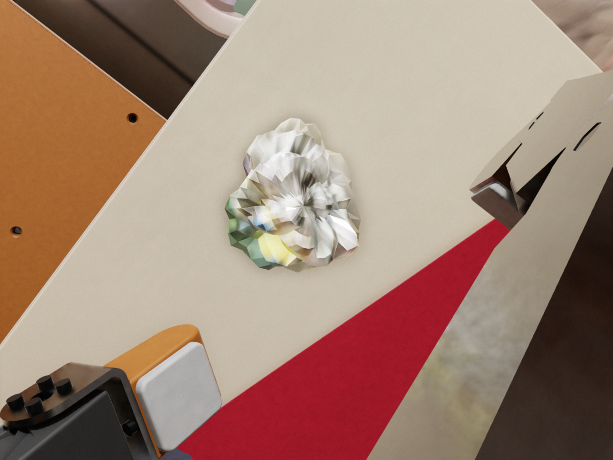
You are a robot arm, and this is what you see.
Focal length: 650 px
Query: How far does the crumpled silvery ball at (280, 198) sit from pixel (222, 241)? In cm, please.
Result: 3.6 cm
Query: Is the distance from the camera to the crumpled silvery ball at (280, 198) smaller than the distance from the camera to pixel (518, 200)? (Y/N)
Result: N
Query: Of pixel (336, 63) and pixel (85, 171), which lies nearer to the camera?
Result: Pixel (336, 63)
Query: Range to pixel (317, 230)? In cm, please.
Result: 23.7 cm
Query: Tell me the distance from the viewpoint to pixel (394, 213). In cm, please.
Result: 26.8 cm
Query: Is pixel (222, 241) more than 40 cm from where the picture was taken? (Y/N)
Result: N
